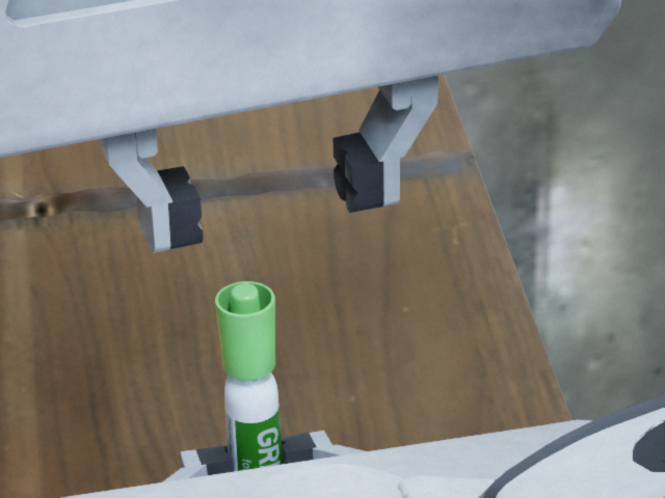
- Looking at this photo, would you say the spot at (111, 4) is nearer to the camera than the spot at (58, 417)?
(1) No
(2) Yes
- 2
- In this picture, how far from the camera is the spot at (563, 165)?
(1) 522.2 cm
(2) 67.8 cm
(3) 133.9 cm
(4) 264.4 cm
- 3
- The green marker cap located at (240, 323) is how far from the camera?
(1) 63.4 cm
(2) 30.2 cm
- 1
